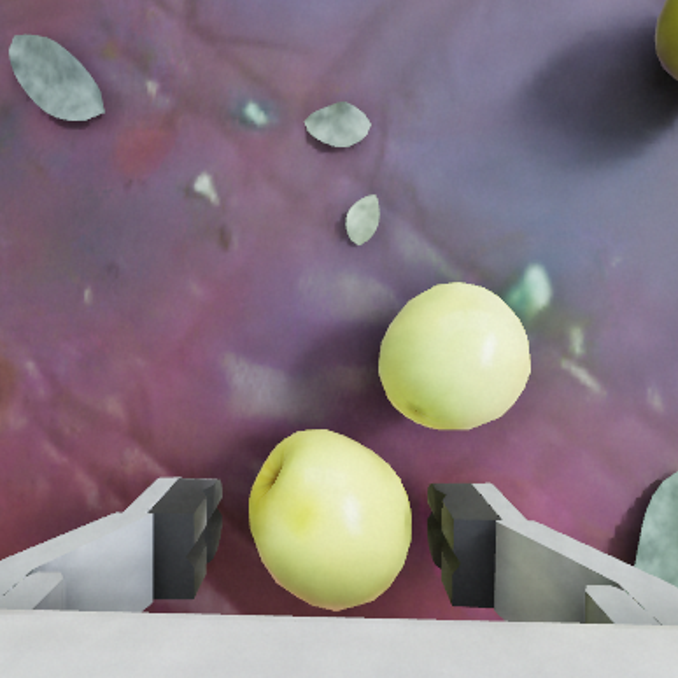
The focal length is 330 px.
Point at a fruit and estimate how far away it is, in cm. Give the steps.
Position in the image: (321, 514)
Endpoints: (254, 483), (404, 558)
Size in pixels = √((404 − 254)² + (558 − 483)²) = 168 px
Actual size ≈ 3.6 cm
Distance = focal length × actual size ÷ size in pixels = 330 × 3.6 ÷ 168 = 7.1 cm
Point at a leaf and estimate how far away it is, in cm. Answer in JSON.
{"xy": [44, 70], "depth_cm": 10.3}
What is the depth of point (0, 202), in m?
0.106
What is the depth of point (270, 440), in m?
0.102
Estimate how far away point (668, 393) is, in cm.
9.3
